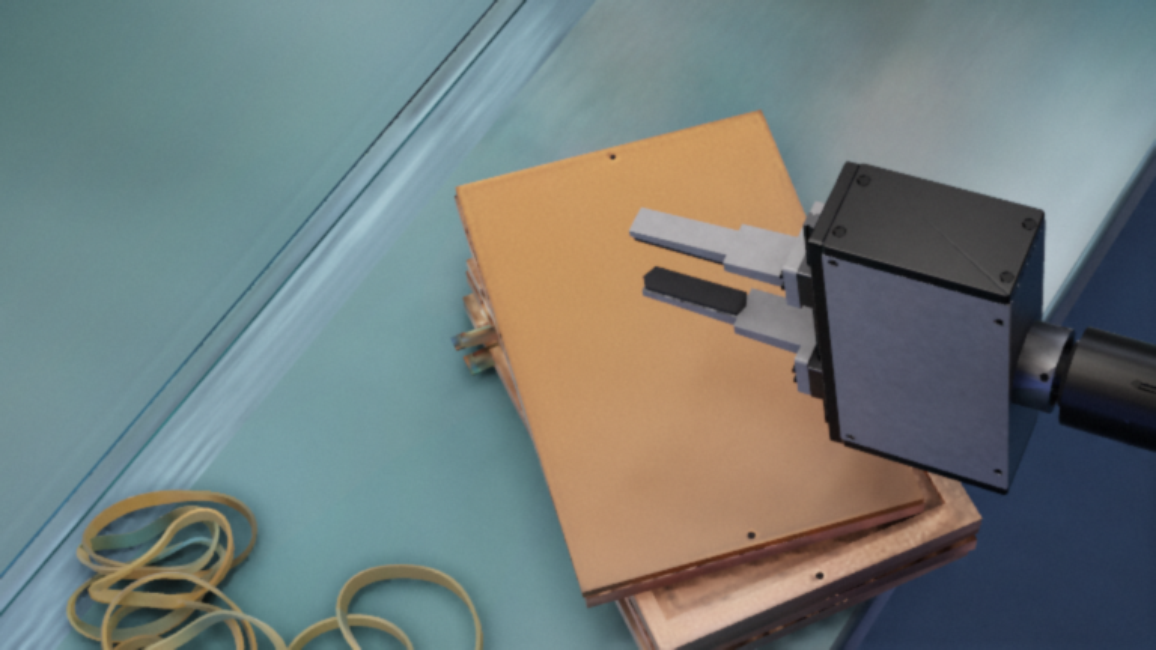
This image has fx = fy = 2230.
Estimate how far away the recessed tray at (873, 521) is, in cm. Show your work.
Physical size ≈ 16.9 cm
Edge pixels: (585, 603), (923, 506)
Size in pixels = √((923 - 585)² + (603 - 506)²) = 352 px
Depth = focal length · physical size / size in pixels = 2230 · 16.9 / 352 = 107.1 cm
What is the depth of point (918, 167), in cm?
124.0
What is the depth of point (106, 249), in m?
1.243
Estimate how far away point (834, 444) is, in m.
1.078
